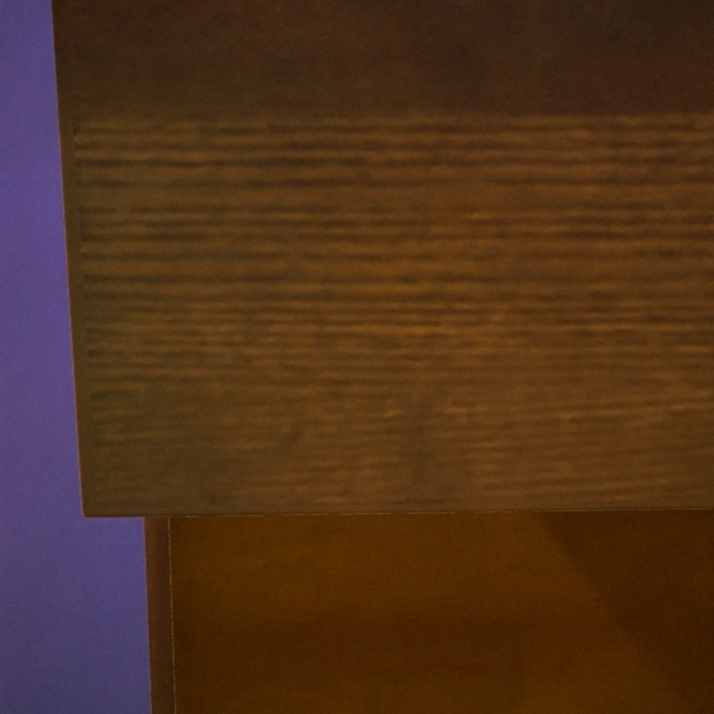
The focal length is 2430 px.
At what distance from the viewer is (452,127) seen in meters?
0.442

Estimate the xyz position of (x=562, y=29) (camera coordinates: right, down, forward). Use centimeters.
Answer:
(3.7, -5.9, 43.5)

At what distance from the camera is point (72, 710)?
1.242 m

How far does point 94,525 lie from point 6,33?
0.252m

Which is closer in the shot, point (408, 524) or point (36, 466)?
point (408, 524)

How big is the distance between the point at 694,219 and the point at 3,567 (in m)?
0.807

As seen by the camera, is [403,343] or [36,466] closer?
[403,343]

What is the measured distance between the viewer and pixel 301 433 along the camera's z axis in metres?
0.465

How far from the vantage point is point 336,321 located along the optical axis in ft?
1.497

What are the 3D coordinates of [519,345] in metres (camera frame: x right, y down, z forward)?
(0.031, -0.002, 0.459)

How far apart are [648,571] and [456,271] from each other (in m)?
0.314

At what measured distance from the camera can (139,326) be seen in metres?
0.456

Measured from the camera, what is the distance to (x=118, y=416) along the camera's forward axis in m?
0.463

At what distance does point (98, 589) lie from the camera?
1.215 m

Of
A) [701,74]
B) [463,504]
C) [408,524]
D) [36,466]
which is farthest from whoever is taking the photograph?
[36,466]

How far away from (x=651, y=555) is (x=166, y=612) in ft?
0.506

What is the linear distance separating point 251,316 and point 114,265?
2.7 centimetres

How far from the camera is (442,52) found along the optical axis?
0.437 meters

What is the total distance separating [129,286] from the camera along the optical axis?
0.453 m

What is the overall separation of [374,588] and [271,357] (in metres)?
0.300

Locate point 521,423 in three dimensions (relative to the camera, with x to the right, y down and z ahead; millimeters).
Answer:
(31, 13, 465)

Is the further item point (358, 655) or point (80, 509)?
point (80, 509)

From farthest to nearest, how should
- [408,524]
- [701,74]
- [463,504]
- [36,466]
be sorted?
[36,466]
[408,524]
[463,504]
[701,74]
